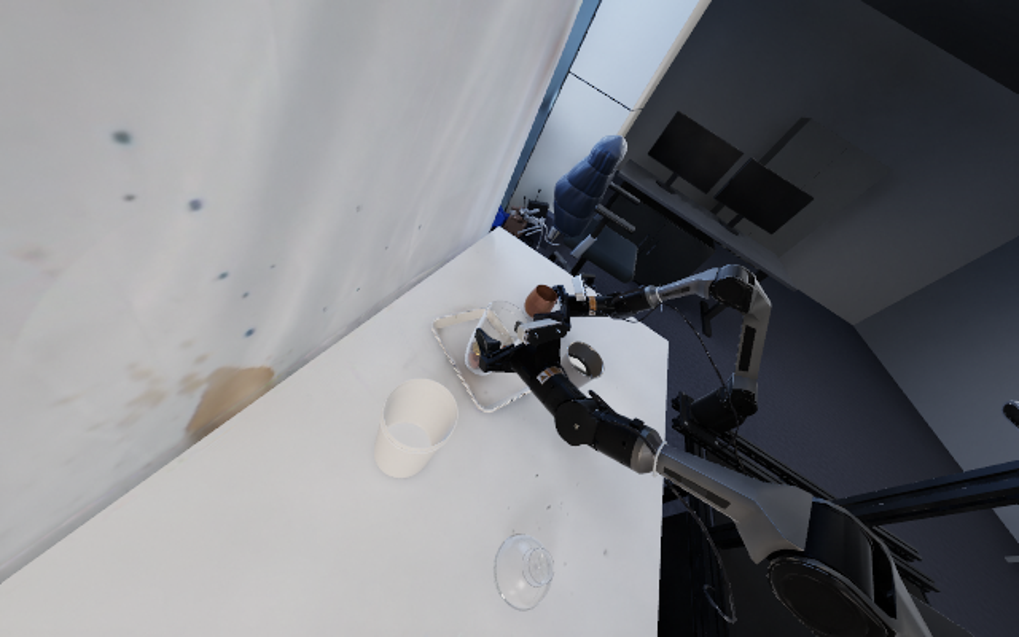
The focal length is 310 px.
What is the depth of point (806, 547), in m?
0.260
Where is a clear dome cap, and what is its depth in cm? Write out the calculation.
Position in the image: (508, 572)
Edge pixels: (499, 593), (545, 548)
Apparent span = √((545 − 499)² + (593 − 548)²) = 64 px
True span ≈ 8.6 cm
Depth = focal length × true span / apparent span = 310 × 8.6 / 64 = 41.7 cm
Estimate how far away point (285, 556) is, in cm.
37.4
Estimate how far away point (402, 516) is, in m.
0.446
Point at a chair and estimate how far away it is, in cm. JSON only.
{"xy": [575, 187], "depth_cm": 172.8}
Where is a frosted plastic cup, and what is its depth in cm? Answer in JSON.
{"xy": [408, 419], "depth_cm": 52.6}
